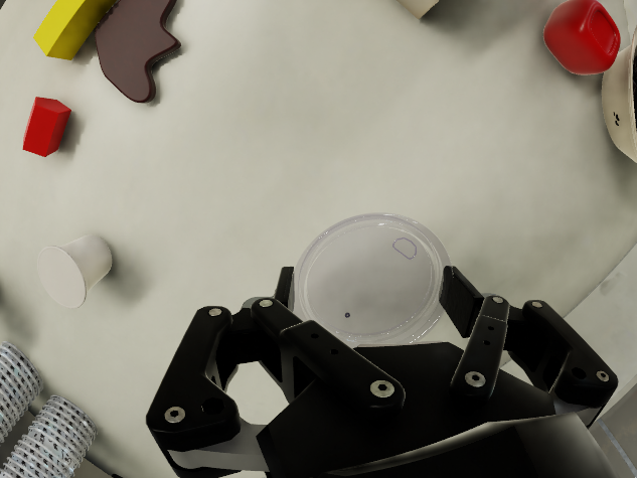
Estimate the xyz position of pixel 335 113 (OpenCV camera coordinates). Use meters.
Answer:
(0.010, -0.075, 0.174)

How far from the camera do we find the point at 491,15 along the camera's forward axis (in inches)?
5.78

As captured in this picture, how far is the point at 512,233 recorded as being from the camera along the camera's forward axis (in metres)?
0.201

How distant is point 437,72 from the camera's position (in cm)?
16.4

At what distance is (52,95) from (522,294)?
1.365 ft

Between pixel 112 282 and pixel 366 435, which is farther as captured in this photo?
pixel 112 282

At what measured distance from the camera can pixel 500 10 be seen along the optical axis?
145mm

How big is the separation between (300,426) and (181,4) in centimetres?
22.7

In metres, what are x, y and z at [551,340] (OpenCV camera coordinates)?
(0.088, 0.038, 0.089)

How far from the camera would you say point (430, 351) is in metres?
0.089

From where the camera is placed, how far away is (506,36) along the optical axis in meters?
0.152

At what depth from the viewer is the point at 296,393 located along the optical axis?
9.4cm

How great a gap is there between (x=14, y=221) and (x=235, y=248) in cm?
23.5

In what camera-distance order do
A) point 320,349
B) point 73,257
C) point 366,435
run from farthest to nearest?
point 73,257 → point 320,349 → point 366,435

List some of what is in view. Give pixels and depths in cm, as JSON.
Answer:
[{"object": "white small cup", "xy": [64, 268], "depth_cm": 15.7}]

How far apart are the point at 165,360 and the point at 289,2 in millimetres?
294

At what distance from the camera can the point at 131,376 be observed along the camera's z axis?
250mm

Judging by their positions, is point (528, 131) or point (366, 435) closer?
point (366, 435)
